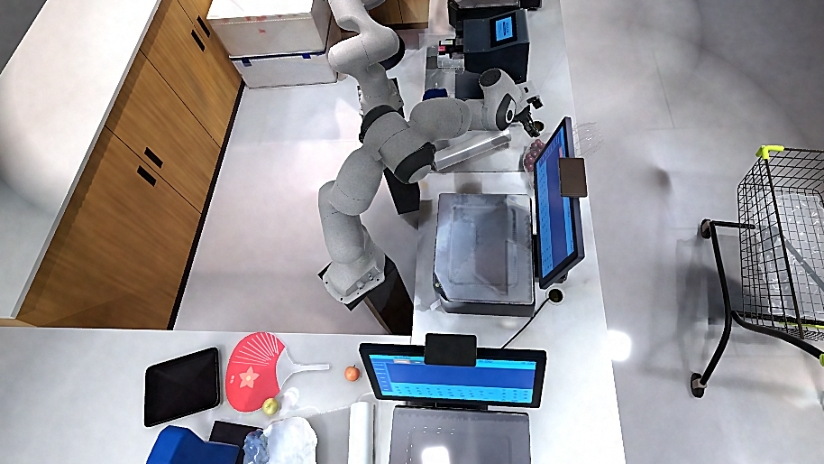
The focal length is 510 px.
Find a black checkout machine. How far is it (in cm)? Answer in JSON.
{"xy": [567, 181], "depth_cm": 117.9}
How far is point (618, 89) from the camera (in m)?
2.993
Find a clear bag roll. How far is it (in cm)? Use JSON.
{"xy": [462, 155], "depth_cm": 187.5}
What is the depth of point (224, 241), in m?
2.773
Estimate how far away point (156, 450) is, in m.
1.174
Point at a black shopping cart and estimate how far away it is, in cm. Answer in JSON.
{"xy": [813, 278], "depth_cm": 183.7}
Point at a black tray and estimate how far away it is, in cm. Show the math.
Location: (198, 391)
Endpoints: (144, 398), (219, 375)
Span in pixels = sqrt((219 - 144)^2 + (398 - 375)^2) = 78 px
Physical span ≈ 23.9 cm
Distance from the camera = focal length * physical span / span in pixels = 510 * 23.9 / 78 = 156.3 cm
